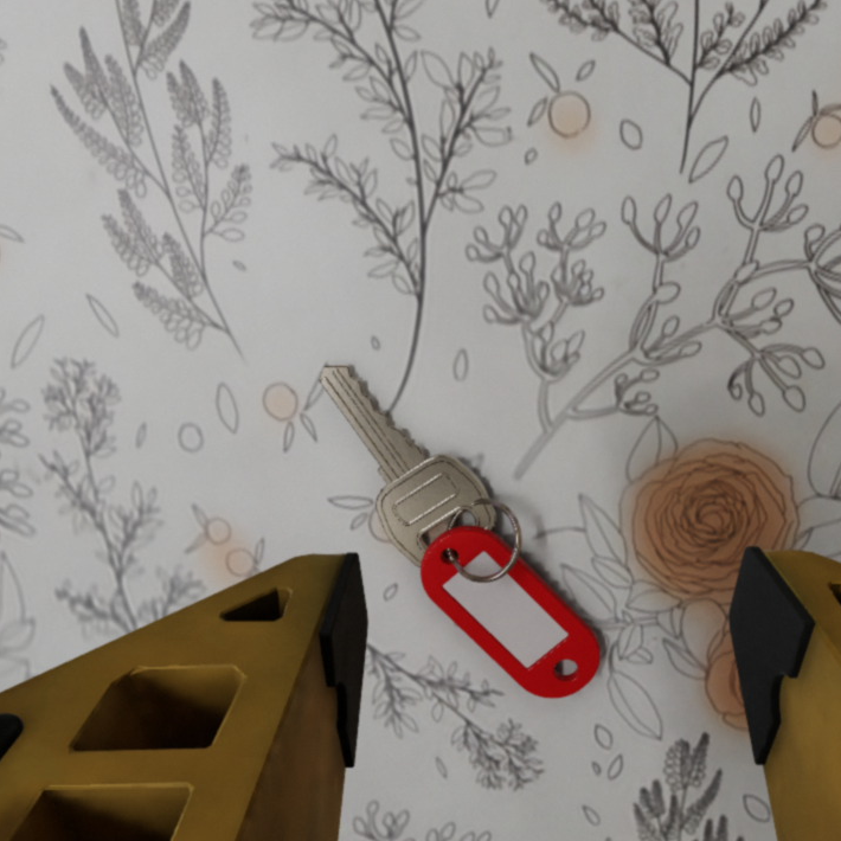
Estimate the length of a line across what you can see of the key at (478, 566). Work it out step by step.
Real size ≈ 9.3 cm
Opposite edges: (342, 366), (567, 696)
Apparent size = sqrt((567 - 342)^2 + (696 - 366)^2) = 399 px
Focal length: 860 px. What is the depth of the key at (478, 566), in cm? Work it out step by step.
Depth = focal length * real size / apparent size = 860 * 9.3 / 399 = 20.0 cm
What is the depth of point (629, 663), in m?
0.204
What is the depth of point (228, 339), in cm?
19.2
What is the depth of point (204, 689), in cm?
7.4
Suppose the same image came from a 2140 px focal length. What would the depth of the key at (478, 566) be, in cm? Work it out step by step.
Depth = focal length * real size / apparent size = 2140 * 9.3 / 399 = 49.9 cm
